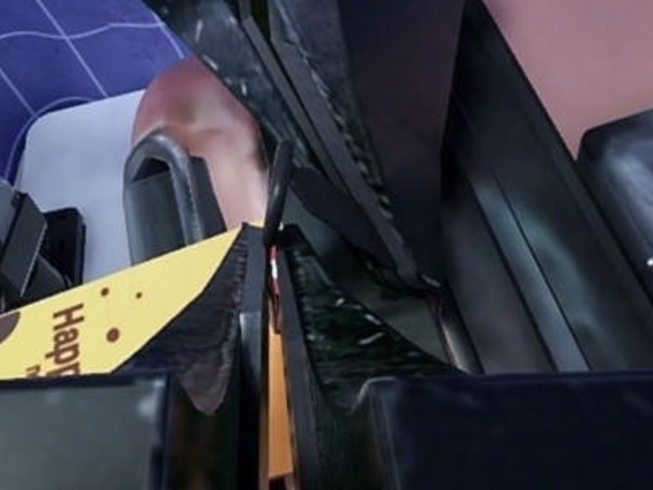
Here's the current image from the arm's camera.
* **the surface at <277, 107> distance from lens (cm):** 13.5
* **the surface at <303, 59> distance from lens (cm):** 13.0
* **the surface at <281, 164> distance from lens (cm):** 11.7
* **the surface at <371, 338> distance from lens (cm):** 8.9
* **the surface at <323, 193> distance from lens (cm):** 12.7
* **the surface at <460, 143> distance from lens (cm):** 20.0
